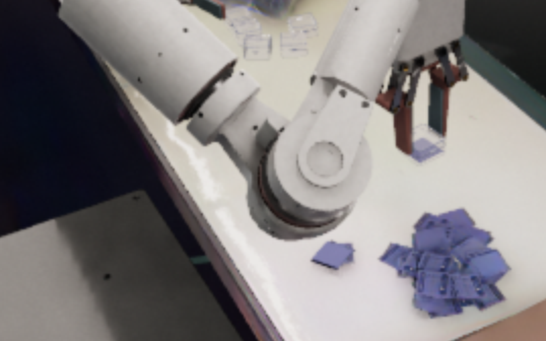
<question>Which is closer: point (203, 285), point (390, 92)? Answer in a sentence.</question>
<answer>Point (390, 92) is in front.</answer>
<question>Would you say point (268, 250) or point (37, 335) is farther from the camera? Tell me briefly.</question>
<answer>point (37, 335)</answer>
<question>What depth does the camera see point (183, 307) at? Report lengths in meters. Tell me briefly.</question>
<answer>1.63 m.</answer>
<question>How much is the distance from point (183, 307) to point (268, 250)? Report lengths in meters. Tell me briefly.</question>
<answer>About 0.49 m apart.</answer>
<question>Camera distance of point (475, 57)? Report lengths in meters. Tell me briefly.</question>
<answer>1.46 m, roughly.</answer>
<question>Depth reading at point (518, 149)? Report lengths in meters. Tell me briefly.</question>
<answer>1.28 m from the camera.</answer>
